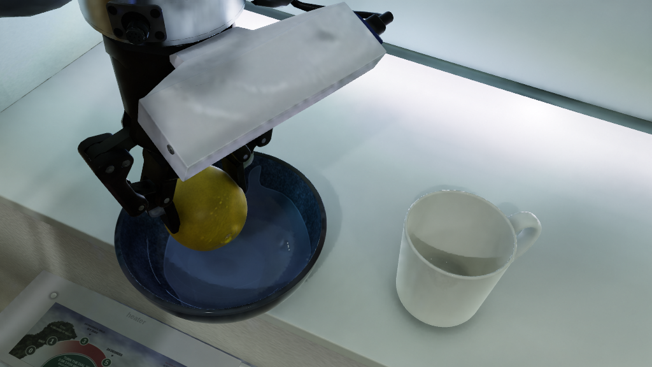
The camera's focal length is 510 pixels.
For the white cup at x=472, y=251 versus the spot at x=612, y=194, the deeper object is the spot at x=612, y=194.
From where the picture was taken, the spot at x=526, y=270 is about 20.4 inches away.
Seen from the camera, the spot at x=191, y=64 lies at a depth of 9.5 inches.
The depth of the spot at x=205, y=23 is 10.1 inches.
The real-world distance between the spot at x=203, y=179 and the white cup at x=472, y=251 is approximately 10.1 inches.
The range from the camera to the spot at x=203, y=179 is 15.7 inches.
